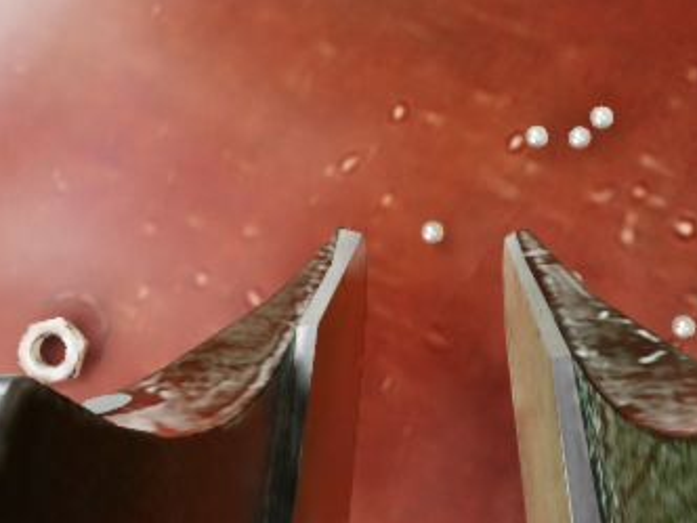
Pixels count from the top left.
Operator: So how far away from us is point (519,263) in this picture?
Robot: In this image, the depth of point (519,263) is roughly 0.119 meters.
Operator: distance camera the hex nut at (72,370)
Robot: The depth at the hex nut at (72,370) is 0.177 meters.
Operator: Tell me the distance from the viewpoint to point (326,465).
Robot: The distance from the camera to point (326,465) comes out to 0.106 meters.
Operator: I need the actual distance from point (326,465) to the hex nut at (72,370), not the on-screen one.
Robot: The Euclidean distance from point (326,465) to the hex nut at (72,370) measures 0.090 meters.
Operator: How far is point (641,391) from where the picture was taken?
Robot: The distance from the camera to point (641,391) comes out to 0.073 meters.
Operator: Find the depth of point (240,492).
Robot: Looking through the camera, point (240,492) is about 0.073 meters away.
